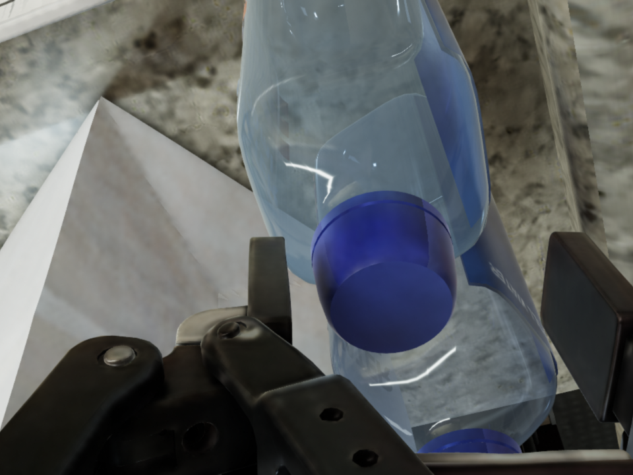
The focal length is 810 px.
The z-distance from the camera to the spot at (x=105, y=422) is 0.104m.
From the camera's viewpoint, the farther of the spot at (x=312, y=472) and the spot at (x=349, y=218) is the spot at (x=349, y=218).
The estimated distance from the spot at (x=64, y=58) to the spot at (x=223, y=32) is 0.066m.
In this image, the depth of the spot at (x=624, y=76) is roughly 0.209m.
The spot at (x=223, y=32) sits 0.320m from the camera.
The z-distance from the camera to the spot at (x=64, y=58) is 0.324m.
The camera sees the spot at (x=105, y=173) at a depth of 0.303m.
